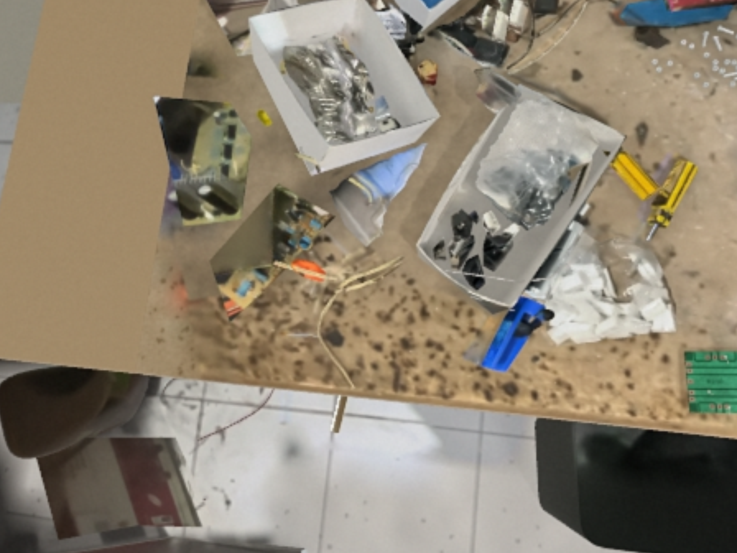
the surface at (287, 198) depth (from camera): 0.635 meters
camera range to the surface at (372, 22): 0.612 meters
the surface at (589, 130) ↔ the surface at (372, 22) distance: 0.223 meters
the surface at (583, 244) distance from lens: 0.586 meters
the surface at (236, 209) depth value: 0.640 meters
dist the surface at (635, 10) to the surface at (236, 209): 0.427 meters
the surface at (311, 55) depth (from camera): 0.638 meters
